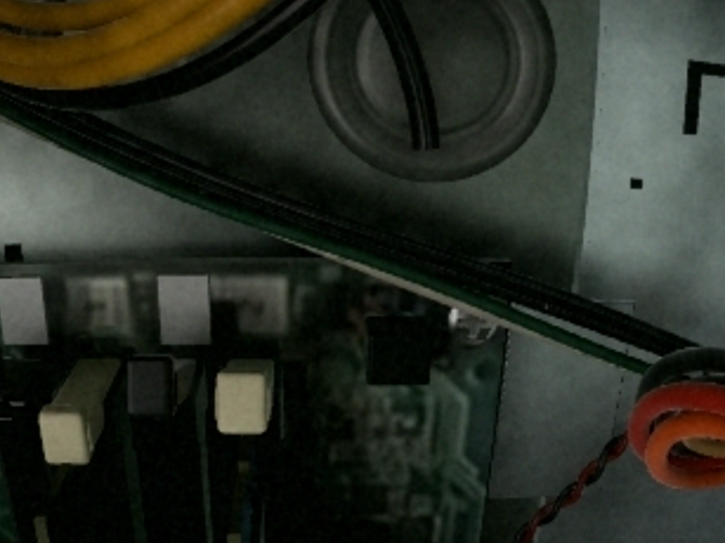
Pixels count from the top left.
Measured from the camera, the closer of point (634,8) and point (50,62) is point (50,62).
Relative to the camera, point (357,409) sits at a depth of 10.5cm.
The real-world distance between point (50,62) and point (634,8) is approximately 7.4cm.
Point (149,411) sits 8.1cm from the camera.
